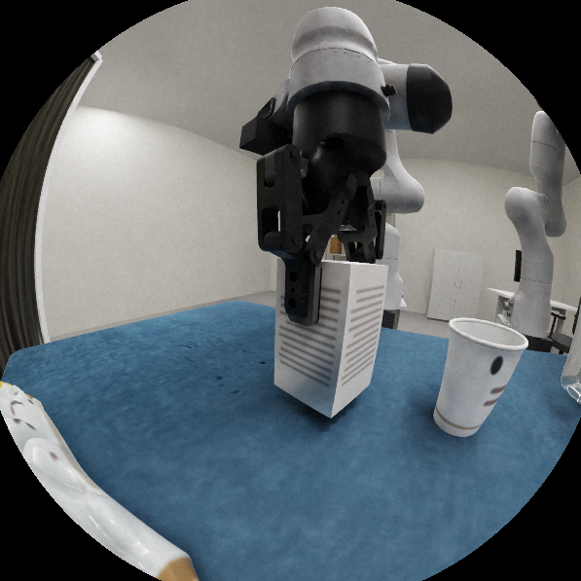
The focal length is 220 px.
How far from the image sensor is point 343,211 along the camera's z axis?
127 millimetres

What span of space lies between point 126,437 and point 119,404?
1.83 inches

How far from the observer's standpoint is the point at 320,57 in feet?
0.306

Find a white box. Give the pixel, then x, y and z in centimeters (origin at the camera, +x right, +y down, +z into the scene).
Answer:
[345,334], at (3.3, 2.6, 12.5)

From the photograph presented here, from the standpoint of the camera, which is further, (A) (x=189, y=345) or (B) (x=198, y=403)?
(A) (x=189, y=345)

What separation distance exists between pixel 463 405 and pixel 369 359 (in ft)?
0.296

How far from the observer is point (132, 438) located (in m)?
0.104

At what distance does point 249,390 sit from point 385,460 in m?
0.139

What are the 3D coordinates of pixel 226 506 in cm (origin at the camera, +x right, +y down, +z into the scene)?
(-3.6, 11.9, 7.2)

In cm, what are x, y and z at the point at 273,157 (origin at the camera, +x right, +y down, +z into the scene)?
(-0.9, -7.1, 10.0)

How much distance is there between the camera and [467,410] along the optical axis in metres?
0.106

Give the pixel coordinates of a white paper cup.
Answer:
(463, 404)

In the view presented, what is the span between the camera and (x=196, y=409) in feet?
0.512

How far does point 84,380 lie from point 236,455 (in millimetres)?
197

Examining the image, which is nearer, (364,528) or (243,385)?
(364,528)

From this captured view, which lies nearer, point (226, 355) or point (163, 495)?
point (163, 495)

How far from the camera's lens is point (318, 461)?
0.112 metres

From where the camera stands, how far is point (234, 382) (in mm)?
205

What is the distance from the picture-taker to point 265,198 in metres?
0.110
